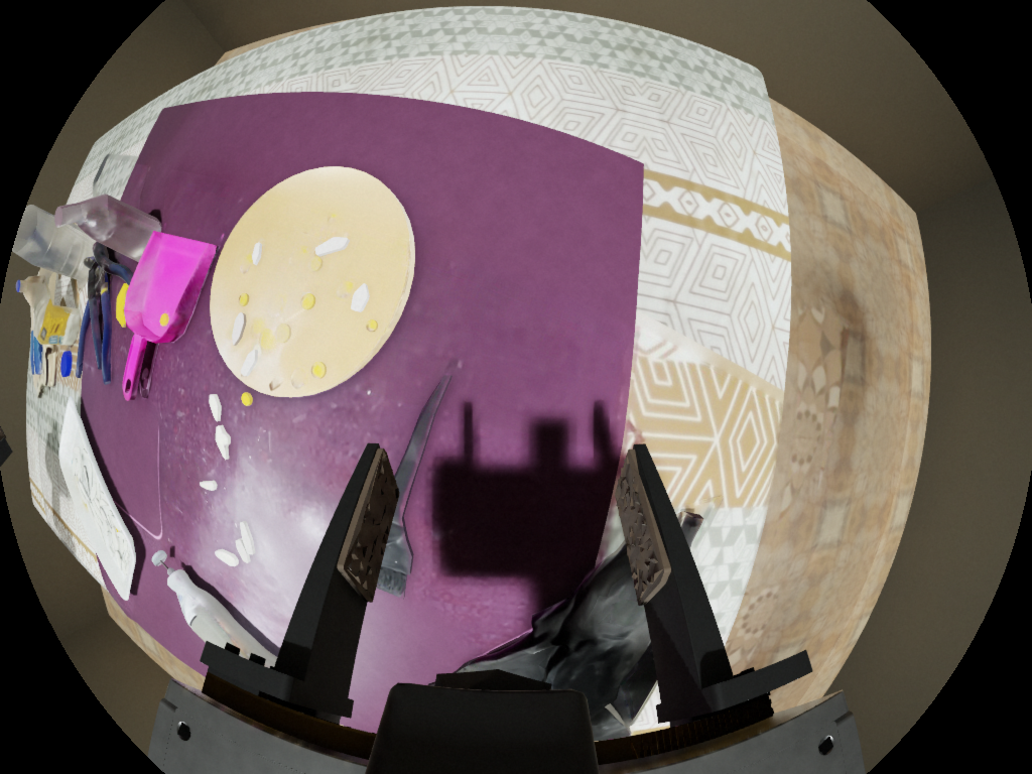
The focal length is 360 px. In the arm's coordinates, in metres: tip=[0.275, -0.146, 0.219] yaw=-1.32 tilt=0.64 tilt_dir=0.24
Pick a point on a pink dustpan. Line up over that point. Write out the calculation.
Pink dustpan: pixel (170, 291)
Where the gripper would land: (510, 433)
Offset right in the image ≈ -0.370 m
Offset up in the image ≈ 0.138 m
Image right, in the arm's axes = (cos(yaw), sin(yaw)) = (cos(-1.32), sin(-1.32)) = (0.248, -0.969)
Image up, in the arm's axes = (-sin(yaw), cos(yaw)) = (0.969, 0.248)
Move = offset right · image right + offset up · image up = -0.370 · (0.248, -0.969) + 0.138 · (0.969, 0.248) = (0.042, 0.393) m
Goal = tip + move = (0.275, -0.146) + (0.042, 0.393) = (0.317, 0.247) m
Length of the move = √(0.042² + 0.393²) = 0.395 m
Lined up to begin with (within 0.02 m)? 0.395 ≥ 0.02, so no
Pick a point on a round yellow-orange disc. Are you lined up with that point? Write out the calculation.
Round yellow-orange disc: pixel (343, 194)
Where the gripper would land: (510, 433)
Offset right in the image ≈ -0.141 m
Offset up in the image ≈ 0.196 m
Image right, in the arm's axes = (cos(yaw), sin(yaw)) = (cos(-1.32), sin(-1.32)) = (0.248, -0.969)
Image up, in the arm's axes = (-sin(yaw), cos(yaw)) = (0.969, 0.248)
Move = offset right · image right + offset up · image up = -0.141 · (0.248, -0.969) + 0.196 · (0.969, 0.248) = (0.155, 0.185) m
Goal = tip + move = (0.275, -0.146) + (0.155, 0.185) = (0.430, 0.039) m
Length of the move = √(0.155² + 0.185²) = 0.241 m
Lined up (within 0.02 m)? 0.241 ≥ 0.02, so no
